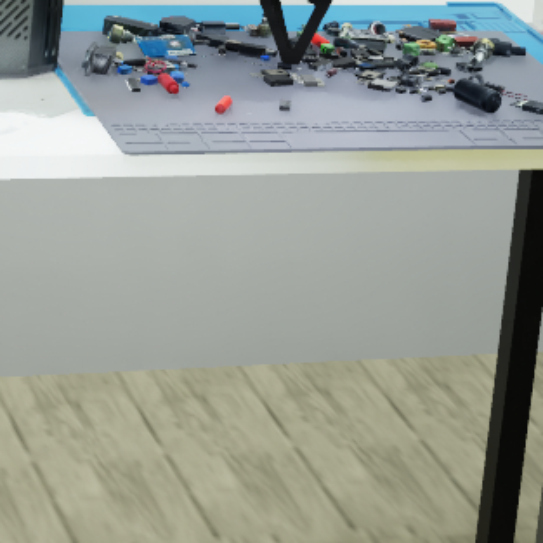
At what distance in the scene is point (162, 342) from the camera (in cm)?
399.8

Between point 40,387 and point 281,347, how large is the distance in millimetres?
349

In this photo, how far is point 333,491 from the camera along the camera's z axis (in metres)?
3.70

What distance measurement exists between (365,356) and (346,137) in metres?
1.79

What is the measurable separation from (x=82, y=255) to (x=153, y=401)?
21.2cm

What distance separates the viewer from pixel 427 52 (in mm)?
2545

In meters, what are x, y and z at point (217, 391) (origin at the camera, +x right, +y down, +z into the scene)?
(-0.071, 0.158, 3.960)

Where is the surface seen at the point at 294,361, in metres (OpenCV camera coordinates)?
(0.031, 0.123, 4.072)

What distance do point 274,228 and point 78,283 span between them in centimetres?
27.5

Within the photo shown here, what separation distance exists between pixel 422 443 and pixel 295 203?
1.222 ft

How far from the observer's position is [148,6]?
2.63 meters

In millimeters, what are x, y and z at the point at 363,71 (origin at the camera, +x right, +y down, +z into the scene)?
(76, -165, 2470)

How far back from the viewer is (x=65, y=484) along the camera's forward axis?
364.9 cm

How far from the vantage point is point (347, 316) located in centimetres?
407.3

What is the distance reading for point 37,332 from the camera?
12.905ft

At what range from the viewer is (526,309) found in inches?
119.54

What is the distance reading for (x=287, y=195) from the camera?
397.6 centimetres

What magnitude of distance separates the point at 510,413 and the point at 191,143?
2.909ft
